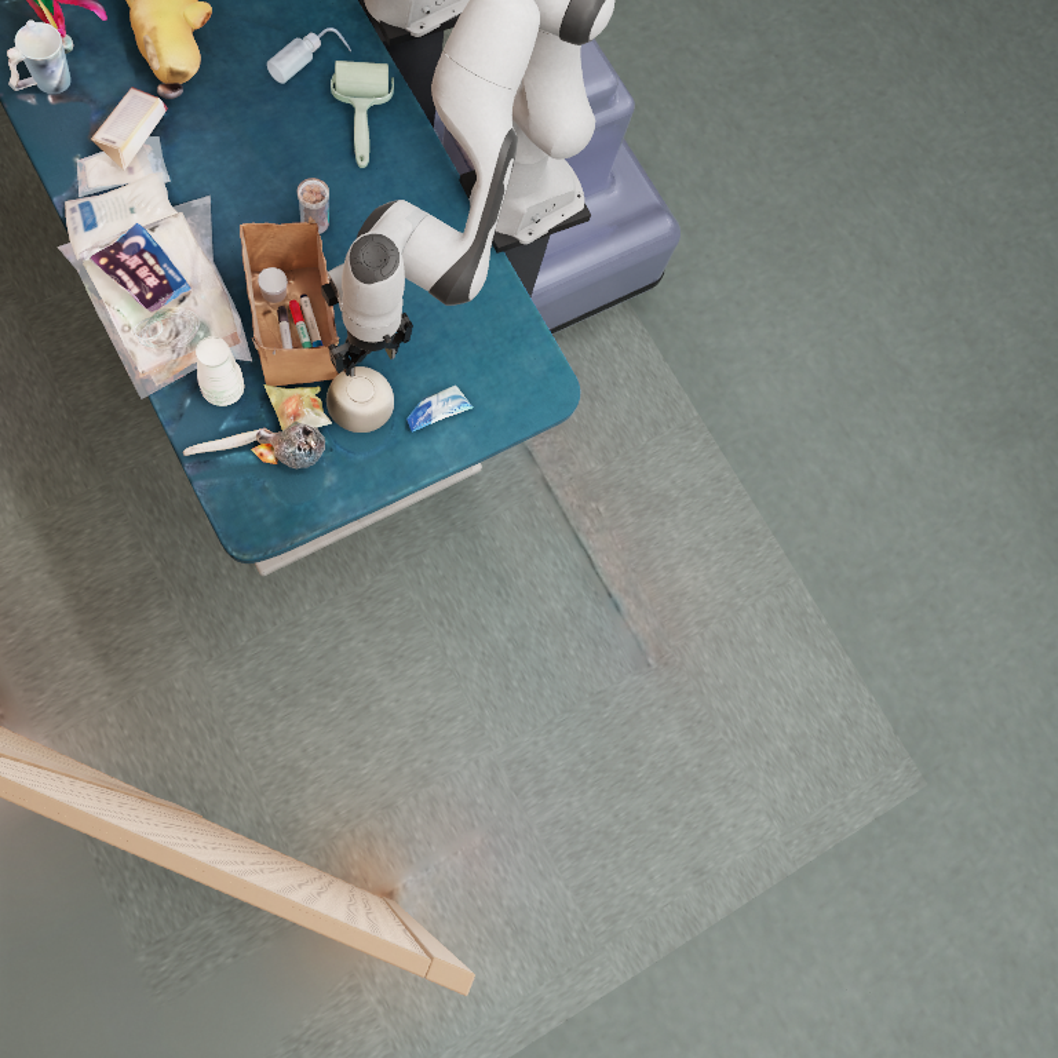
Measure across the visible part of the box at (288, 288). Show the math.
Actual span ~ 27.1 cm
Edges: (281, 224), (300, 382)
Span in the image = sqrt((300 - 281)**2 + (382 - 224)**2) = 159 px
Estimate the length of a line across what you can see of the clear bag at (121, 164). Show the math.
Actual span ~ 15.6 cm
Edges: (77, 172), (163, 158)
Span in the image = sqrt((163 - 77)**2 + (172 - 158)**2) = 87 px
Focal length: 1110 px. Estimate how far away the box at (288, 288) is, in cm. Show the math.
Depth = focal length * actual span / span in the image = 1110 * 27.1 / 159 = 189.2 cm
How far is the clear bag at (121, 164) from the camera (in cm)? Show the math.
Depth = focal length * actual span / span in the image = 1110 * 15.6 / 87 = 199.0 cm
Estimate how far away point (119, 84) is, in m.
2.110
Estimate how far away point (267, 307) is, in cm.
202.1
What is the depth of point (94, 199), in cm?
201.4
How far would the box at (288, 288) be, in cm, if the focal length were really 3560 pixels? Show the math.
Depth = focal length * actual span / span in the image = 3560 * 27.1 / 159 = 606.8 cm
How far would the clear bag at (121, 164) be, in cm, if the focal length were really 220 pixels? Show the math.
Depth = focal length * actual span / span in the image = 220 * 15.6 / 87 = 39.4 cm
